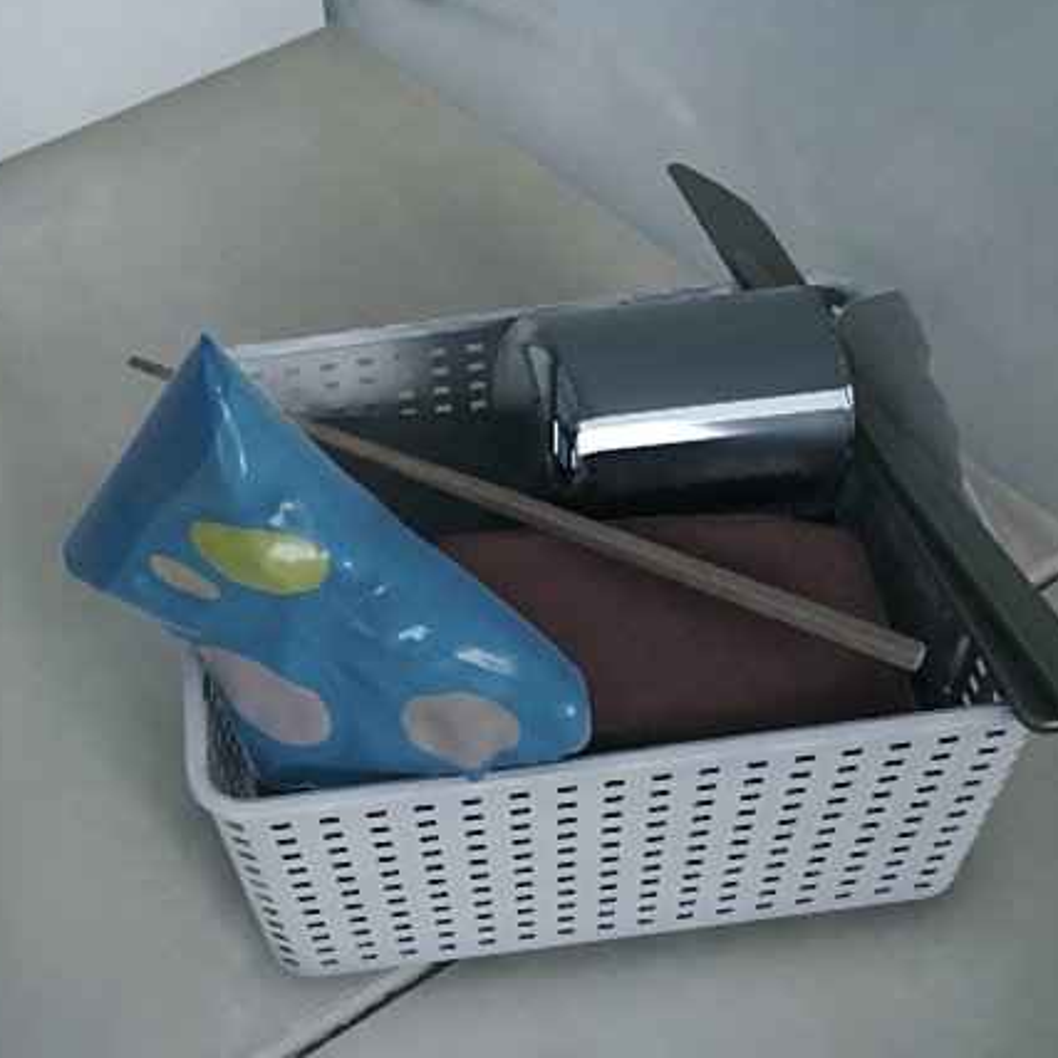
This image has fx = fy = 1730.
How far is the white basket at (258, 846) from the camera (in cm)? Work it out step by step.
Actual size ≈ 19.6 cm
Edges: (203, 807), (988, 810)
Size in pixels = √((988 - 203)² + (810 - 807)²) = 785 px
Distance from the camera = focal length · actual size / size in pixels = 1730 · 19.6 / 785 = 43.2 cm
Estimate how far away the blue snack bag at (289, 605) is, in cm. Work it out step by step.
Actual size ≈ 11.1 cm
Edges: (121, 455), (480, 777)
Size in pixels = √((480 - 121)² + (777 - 455)²) = 482 px
Distance from the camera = focal length · actual size / size in pixels = 1730 · 11.1 / 482 = 39.8 cm
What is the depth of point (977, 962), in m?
0.458
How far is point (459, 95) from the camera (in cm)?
77.8
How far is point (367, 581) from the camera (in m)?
0.384
